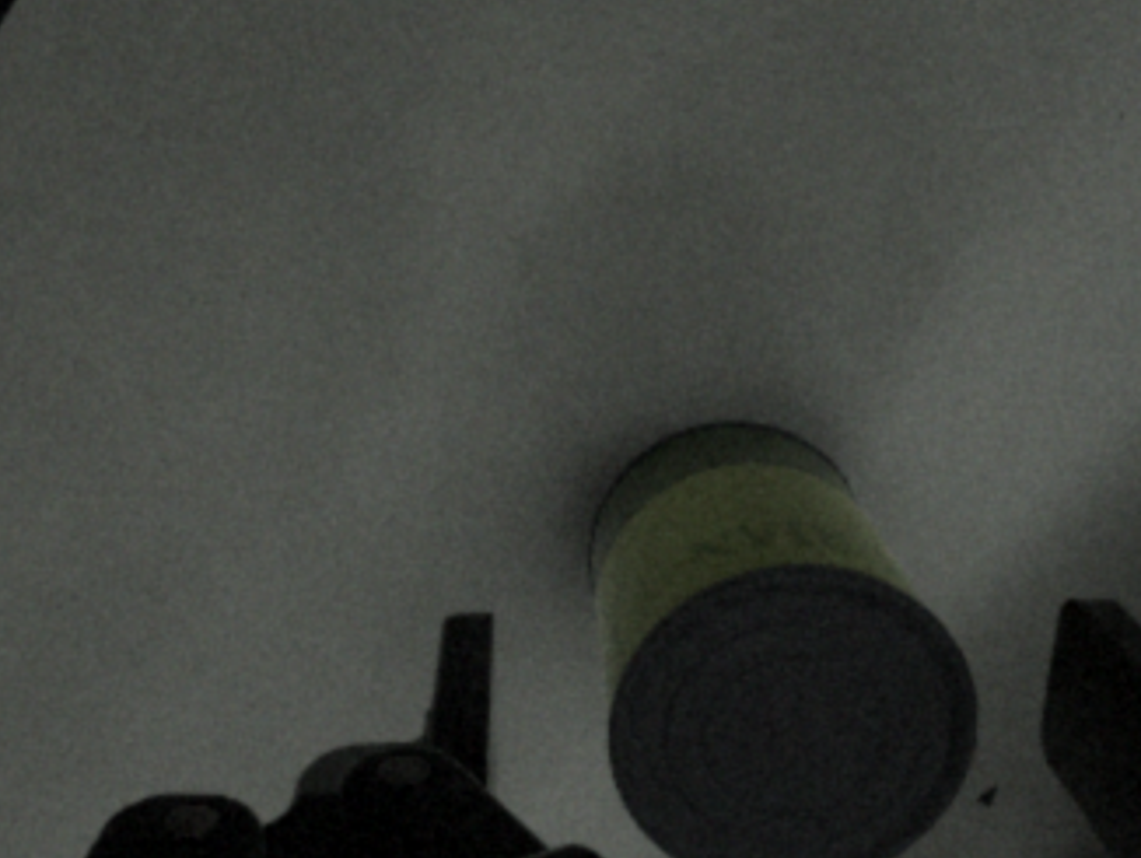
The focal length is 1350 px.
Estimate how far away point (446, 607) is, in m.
0.223
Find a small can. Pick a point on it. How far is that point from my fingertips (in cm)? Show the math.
Where the fingertips would meet: pixel (761, 648), depth ≈ 17.4 cm
Small can: pixel (722, 537), depth ≈ 16.7 cm
Forward = object depth - fingertip depth = 16.7 - 17.4 = -0.7 cm
Right of the fingertips ≈ -0.6 cm
Down from the fingertips ≈ -1.4 cm
Total distance = √(forward² + right² + down²) = √((-0.7)² + (-0.6)² + (-1.4)²) = 1.7 cm
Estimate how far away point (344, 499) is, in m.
0.216
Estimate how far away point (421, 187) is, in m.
0.197
